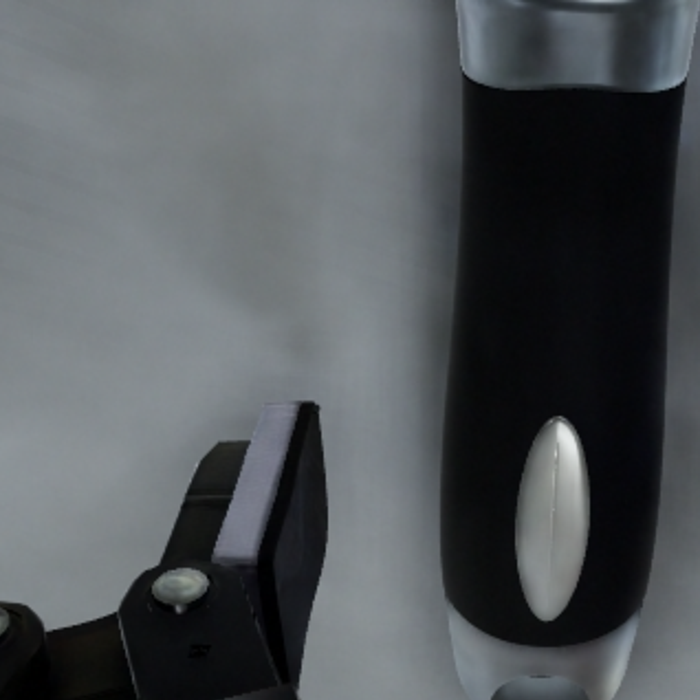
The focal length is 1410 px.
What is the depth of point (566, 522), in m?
0.175
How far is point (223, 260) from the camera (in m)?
0.184
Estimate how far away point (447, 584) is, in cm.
19.5
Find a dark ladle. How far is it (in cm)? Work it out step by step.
Pixel: (580, 419)
Edges: (447, 362), (666, 370)
Apparent size = √((666 − 447)² + (370 − 362)²) = 219 px
Real size ≈ 2.6 cm
Distance from the camera = focal length × real size / apparent size = 1410 × 2.6 / 219 = 16.7 cm
